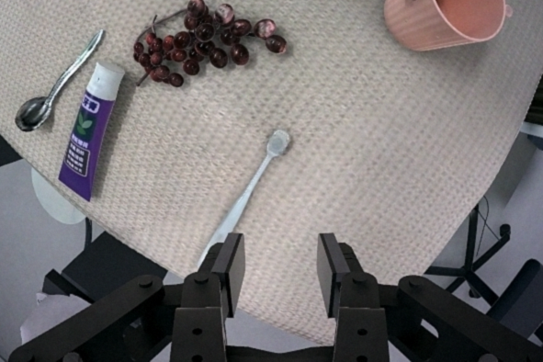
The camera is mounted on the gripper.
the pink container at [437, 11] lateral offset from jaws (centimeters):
11.0 to the right
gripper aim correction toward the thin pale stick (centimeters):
0.3 to the left / 3.8 up
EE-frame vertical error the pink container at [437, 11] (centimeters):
13.8 up
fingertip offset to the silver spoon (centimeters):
29.4 to the left / 7.0 up / 13.5 forward
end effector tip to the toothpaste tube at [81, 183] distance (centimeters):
25.6
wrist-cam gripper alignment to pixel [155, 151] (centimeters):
12.9 to the left / 2.3 up
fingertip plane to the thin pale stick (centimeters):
14.5
